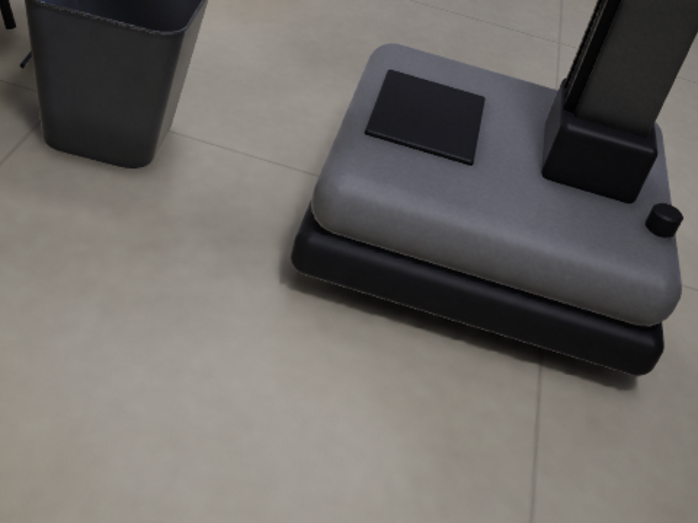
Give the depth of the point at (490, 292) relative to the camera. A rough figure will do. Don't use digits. one hundred twenty-nine centimetres
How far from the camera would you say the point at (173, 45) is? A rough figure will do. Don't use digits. one hundred thirty-five centimetres
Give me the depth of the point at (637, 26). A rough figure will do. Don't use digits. one hundred twenty-five centimetres
